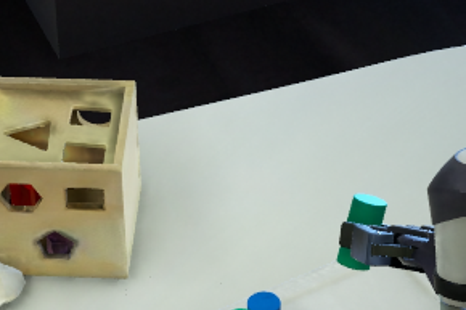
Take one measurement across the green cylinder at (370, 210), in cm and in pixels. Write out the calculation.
Real size: about 2.9 cm
Edge pixels: (350, 206), (383, 214)
Size in pixels = sqrt((383 - 350)^2 + (214 - 206)^2) = 34 px
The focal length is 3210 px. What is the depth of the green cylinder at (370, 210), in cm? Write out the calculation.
Depth = focal length * real size / size in pixels = 3210 * 2.9 / 34 = 273.8 cm
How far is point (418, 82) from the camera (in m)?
3.294
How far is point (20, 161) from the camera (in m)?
3.036
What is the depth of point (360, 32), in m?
4.559
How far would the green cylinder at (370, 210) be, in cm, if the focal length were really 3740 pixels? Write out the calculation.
Depth = focal length * real size / size in pixels = 3740 * 2.9 / 34 = 319.0 cm
